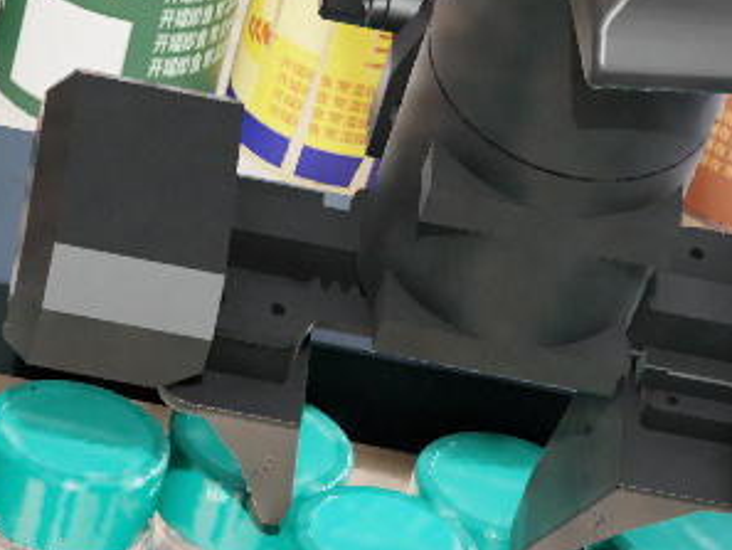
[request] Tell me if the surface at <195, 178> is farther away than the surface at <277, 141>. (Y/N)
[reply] N.
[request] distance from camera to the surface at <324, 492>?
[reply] 0.983 metres.
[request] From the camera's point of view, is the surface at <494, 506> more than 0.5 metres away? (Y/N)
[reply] Y.
